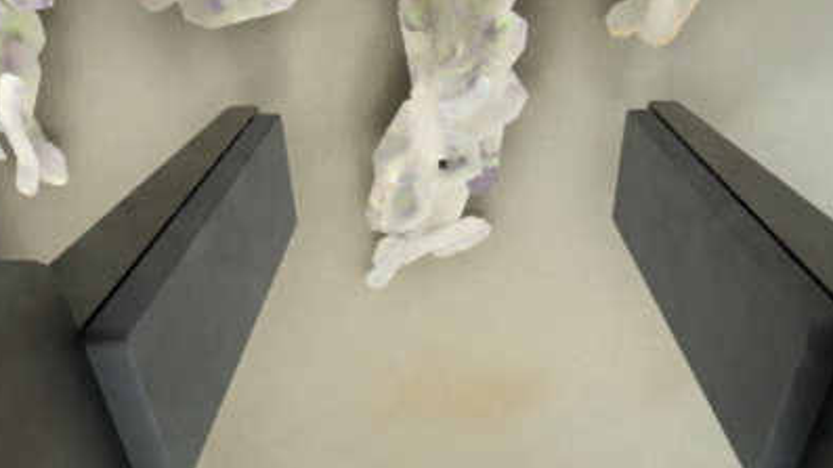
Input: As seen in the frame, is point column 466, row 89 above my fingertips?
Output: Yes.
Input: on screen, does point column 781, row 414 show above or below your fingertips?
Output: Below.
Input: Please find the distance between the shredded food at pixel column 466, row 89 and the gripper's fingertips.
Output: Roughly 1.2 cm.
